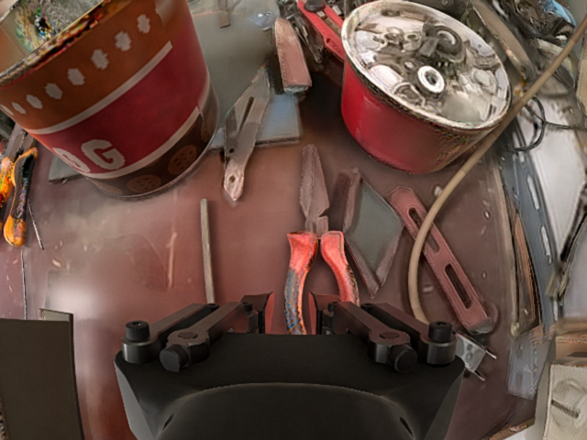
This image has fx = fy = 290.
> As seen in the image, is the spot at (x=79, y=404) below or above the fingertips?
below
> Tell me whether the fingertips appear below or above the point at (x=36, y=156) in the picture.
below
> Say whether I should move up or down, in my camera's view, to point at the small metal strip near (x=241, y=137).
up
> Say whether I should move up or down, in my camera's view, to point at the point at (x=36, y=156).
up
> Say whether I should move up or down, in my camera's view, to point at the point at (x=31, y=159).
up
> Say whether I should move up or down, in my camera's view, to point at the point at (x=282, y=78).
up
